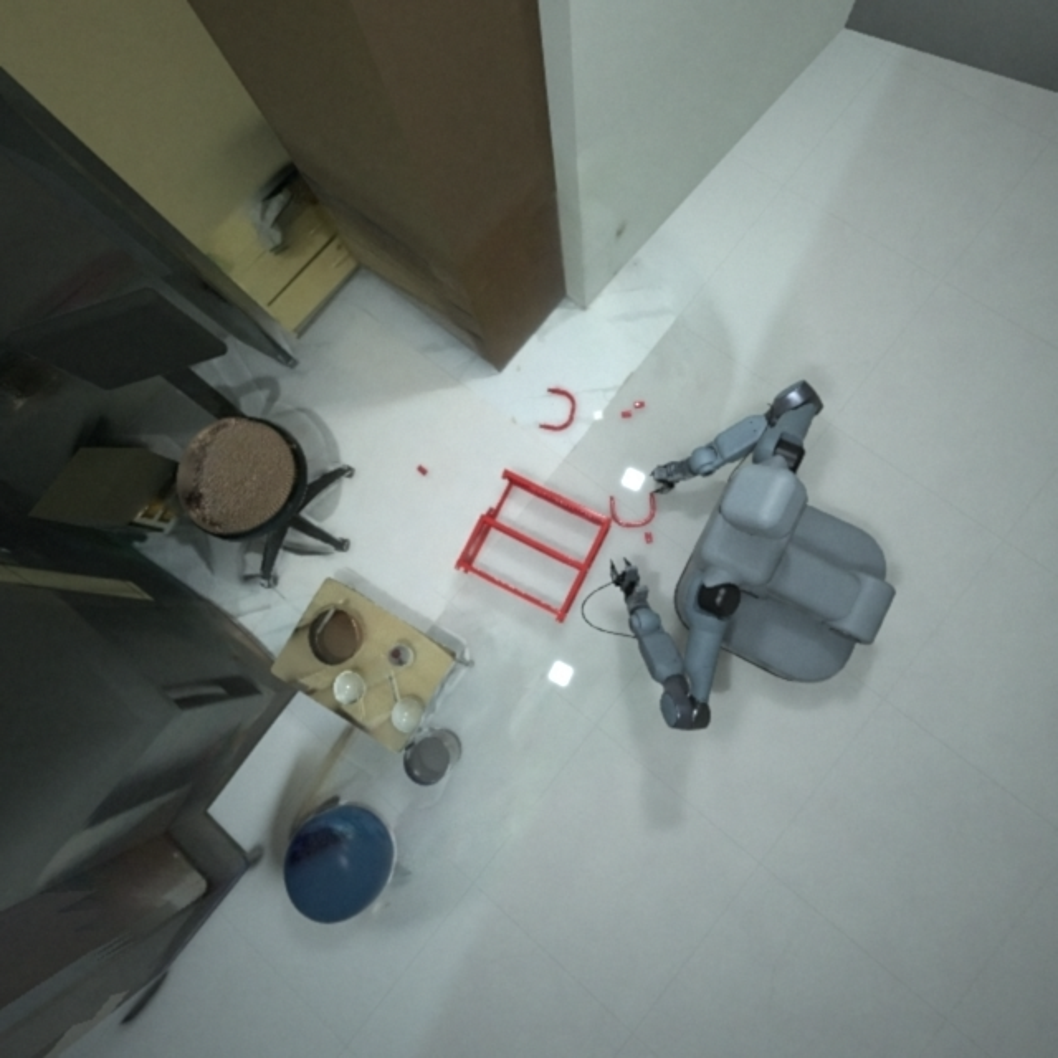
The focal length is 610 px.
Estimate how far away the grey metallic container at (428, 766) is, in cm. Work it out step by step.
True span ≈ 21.9 cm
Edges: (408, 777), (456, 738)
Span in pixels = √((456 - 408)² + (777 - 738)²) = 62 px
Depth = focal length · true span / span in pixels = 610 · 21.9 / 62 = 215.5 cm
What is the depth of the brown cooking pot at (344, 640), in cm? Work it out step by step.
True span ≈ 19.4 cm
Edges: (315, 656), (355, 616)
Span in pixels = √((355 - 315)² + (656 - 616)²) = 57 px
Depth = focal length · true span / span in pixels = 610 · 19.4 / 57 = 207.6 cm
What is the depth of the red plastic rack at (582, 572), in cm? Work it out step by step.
True span ≈ 45.5 cm
Edges: (479, 517), (588, 572)
Span in pixels = √((588 - 479)² + (572 - 517)²) = 122 px
Depth = focal length · true span / span in pixels = 610 · 45.5 / 122 = 227.5 cm
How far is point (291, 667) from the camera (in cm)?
220.1
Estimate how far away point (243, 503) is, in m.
2.038
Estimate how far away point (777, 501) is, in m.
1.307
